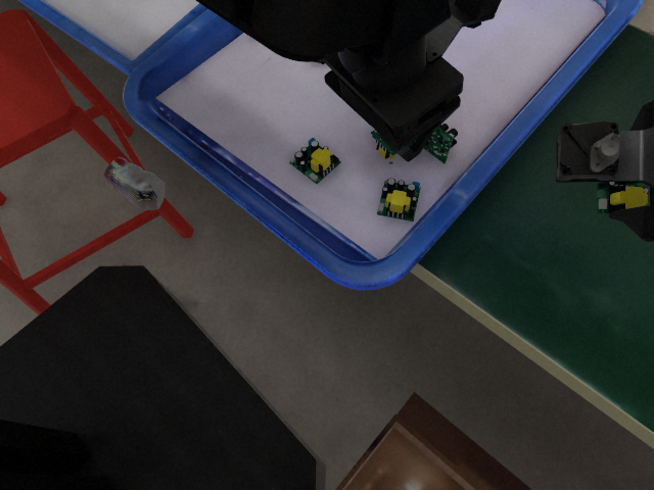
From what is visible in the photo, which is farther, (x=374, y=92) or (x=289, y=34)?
(x=374, y=92)

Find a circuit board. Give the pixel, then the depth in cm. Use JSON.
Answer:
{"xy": [399, 197], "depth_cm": 45.4}

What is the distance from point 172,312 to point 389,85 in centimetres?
72.4

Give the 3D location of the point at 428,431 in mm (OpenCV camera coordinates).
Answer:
(138, 253, 734)

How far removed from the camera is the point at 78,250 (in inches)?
46.17

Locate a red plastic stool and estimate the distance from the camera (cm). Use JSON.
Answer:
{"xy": [27, 108], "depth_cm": 91.9}

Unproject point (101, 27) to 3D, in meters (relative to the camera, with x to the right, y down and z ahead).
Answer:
(-0.249, -0.241, 0.597)

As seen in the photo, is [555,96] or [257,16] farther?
[555,96]

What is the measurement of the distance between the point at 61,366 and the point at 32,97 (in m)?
0.473

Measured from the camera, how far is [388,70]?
376 mm

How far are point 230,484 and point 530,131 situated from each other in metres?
0.705

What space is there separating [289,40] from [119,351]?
2.656 ft

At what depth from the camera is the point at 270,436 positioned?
88.8 cm

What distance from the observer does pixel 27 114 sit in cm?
91.3

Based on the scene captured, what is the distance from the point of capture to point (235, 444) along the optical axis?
0.887m

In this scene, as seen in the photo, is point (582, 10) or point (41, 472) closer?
point (582, 10)

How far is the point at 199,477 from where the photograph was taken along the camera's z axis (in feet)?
2.857

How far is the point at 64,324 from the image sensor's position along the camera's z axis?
996mm

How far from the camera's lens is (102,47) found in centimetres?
55.6
